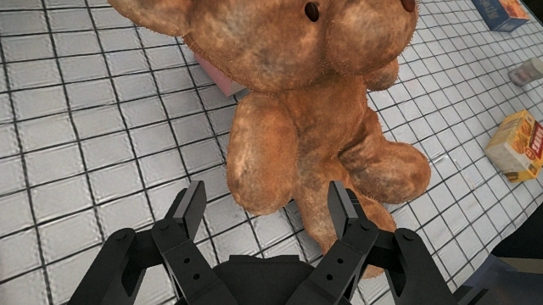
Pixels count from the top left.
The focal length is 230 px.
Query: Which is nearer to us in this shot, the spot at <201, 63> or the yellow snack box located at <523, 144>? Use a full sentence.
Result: In this photo, of the spot at <201, 63> and the yellow snack box located at <523, 144>, the one closer to the camera is the spot at <201, 63>.
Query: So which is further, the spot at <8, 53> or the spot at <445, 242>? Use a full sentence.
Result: Of the spot at <8, 53> and the spot at <445, 242>, the camera is farther from the spot at <445, 242>.
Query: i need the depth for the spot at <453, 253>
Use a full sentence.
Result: The spot at <453, 253> appears at a camera distance of 345 millimeters.
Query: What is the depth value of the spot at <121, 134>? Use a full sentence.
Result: From the viewpoint of this photo, the spot at <121, 134> is 271 millimeters away.
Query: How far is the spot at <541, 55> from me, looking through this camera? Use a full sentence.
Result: The spot at <541, 55> sits 681 millimeters from the camera.
